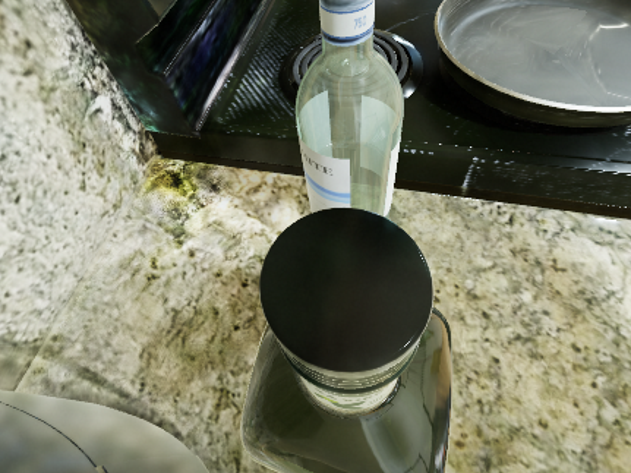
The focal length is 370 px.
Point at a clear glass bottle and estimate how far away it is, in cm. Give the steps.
Pixel: (357, 84)
Opposite edges: (300, 84), (400, 84)
Apparent span = 400 - 300 = 100 px
Real span ≈ 6.4 cm
Depth = focal length · real span / apparent span = 370 · 6.4 / 100 = 23.7 cm
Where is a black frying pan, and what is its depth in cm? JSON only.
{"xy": [504, 57], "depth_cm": 44.9}
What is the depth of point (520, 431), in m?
0.292
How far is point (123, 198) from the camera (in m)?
0.483
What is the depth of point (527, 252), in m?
0.373
